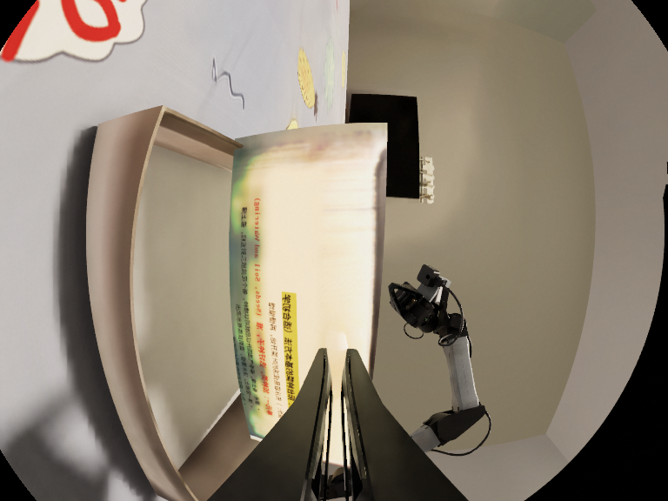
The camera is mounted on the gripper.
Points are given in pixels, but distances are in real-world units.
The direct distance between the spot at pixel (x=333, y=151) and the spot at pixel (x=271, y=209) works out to 1.4 inches.
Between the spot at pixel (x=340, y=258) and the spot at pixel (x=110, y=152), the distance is 3.7 inches.
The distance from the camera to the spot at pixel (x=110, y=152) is 2.5 inches.
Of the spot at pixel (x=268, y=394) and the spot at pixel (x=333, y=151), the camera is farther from the spot at pixel (x=268, y=394).
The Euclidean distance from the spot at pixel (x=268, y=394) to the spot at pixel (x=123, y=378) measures 3.1 inches.
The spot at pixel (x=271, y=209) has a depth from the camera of 4.5 inches.
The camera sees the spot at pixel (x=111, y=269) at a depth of 2.4 inches.
